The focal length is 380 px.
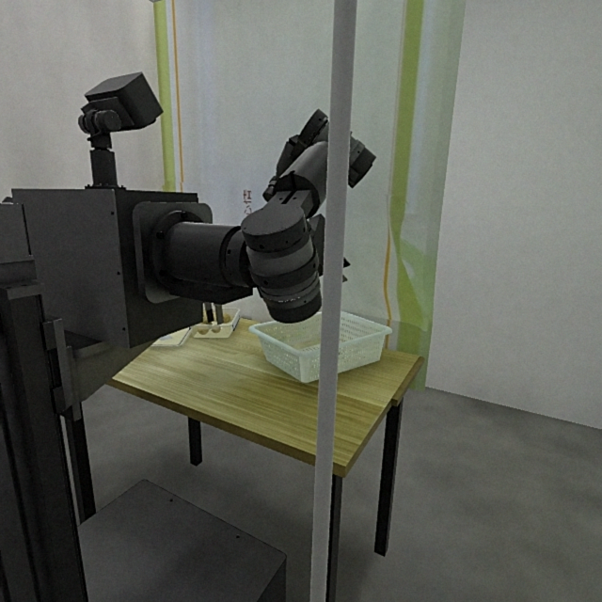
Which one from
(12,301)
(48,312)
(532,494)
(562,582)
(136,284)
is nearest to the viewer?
(12,301)

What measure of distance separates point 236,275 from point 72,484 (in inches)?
64.28

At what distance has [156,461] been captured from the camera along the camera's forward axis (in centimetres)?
178.4

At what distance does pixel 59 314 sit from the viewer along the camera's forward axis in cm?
68.9

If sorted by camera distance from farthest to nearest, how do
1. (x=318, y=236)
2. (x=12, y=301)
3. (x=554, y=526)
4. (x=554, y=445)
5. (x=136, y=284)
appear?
(x=554, y=445) → (x=554, y=526) → (x=318, y=236) → (x=136, y=284) → (x=12, y=301)

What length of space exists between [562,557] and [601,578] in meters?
0.112

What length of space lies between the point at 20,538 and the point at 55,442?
0.164m

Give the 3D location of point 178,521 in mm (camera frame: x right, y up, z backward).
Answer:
(-343, -616, -1059)

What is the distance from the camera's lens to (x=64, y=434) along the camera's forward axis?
1971mm

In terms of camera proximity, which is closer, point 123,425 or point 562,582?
point 562,582

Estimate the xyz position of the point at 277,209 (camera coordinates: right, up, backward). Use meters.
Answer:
(-0.031, 0.123, -0.508)

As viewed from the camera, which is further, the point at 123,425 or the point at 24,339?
the point at 123,425

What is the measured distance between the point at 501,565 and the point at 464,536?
0.142 m

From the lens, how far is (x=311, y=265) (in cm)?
50.3

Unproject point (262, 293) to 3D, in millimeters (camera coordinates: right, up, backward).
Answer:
(-54, 11, -533)

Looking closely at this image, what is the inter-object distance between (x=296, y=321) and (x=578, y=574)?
149.8cm

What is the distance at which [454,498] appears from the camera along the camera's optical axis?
160.7cm

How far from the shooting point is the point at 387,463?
1.245 m

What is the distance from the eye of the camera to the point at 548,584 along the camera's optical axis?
4.092ft

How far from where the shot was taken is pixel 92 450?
185.2cm

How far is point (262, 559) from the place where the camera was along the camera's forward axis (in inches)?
37.54

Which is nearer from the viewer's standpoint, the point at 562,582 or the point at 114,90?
the point at 114,90

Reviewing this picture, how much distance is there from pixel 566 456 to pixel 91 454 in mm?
2331
